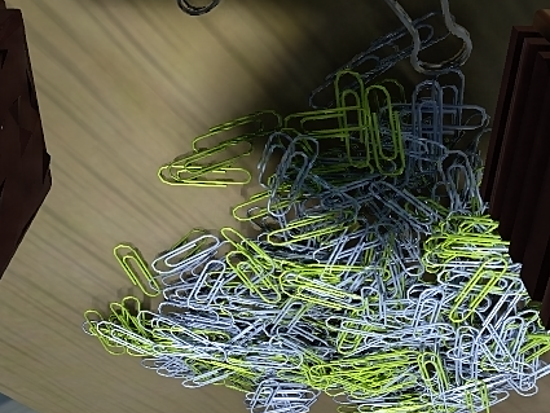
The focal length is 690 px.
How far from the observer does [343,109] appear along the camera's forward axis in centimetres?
20.1

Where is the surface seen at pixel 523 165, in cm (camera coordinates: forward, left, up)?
(6.8, -2.5, 0.4)

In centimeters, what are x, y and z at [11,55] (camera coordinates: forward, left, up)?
(6.7, 2.5, 1.5)

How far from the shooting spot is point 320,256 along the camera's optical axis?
24.5 centimetres

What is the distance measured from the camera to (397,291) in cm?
25.5

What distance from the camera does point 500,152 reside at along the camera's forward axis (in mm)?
77

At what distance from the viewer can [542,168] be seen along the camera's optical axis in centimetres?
6.4

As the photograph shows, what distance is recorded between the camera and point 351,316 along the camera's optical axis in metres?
0.261

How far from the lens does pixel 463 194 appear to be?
0.230 metres

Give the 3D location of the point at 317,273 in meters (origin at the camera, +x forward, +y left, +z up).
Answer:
(0.241, -0.015, -0.023)

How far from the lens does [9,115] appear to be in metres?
0.069

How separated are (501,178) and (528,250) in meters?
0.011

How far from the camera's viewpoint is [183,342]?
278 mm
